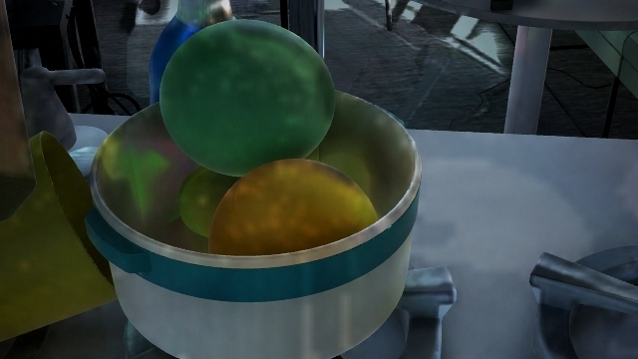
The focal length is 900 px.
the spot at (4, 242) z-depth: 33.5 cm
front-most of the spot at (45, 155), the spot at (569, 165): The spot at (45, 155)
viewer distance to the spot at (257, 40): 32.9 cm
the spot at (268, 325) depth from viewpoint: 30.4 cm
